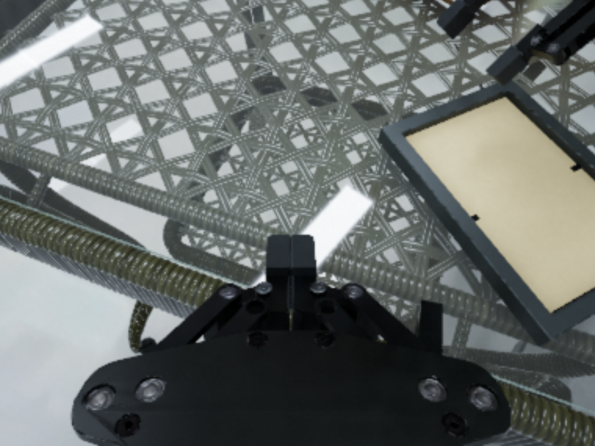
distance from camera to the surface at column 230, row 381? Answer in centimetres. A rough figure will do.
approximately 9 centimeters

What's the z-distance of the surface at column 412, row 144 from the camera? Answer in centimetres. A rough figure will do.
approximately 28 centimeters

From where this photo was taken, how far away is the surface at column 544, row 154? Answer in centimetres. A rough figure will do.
approximately 28 centimeters

